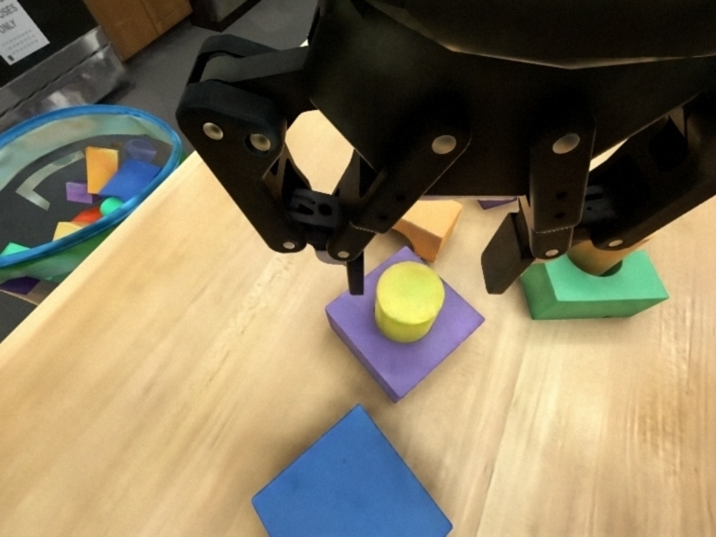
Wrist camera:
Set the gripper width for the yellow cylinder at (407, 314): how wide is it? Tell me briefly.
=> To fit around the yellow cylinder at (407, 314), the fingers should spread 3.6 cm.
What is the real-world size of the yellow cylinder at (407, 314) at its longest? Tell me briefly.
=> The physical length of the yellow cylinder at (407, 314) comes to roughly 5.1 cm.
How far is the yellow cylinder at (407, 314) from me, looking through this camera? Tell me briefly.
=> Along the camera's viewing axis, the yellow cylinder at (407, 314) is 17.7 cm out.
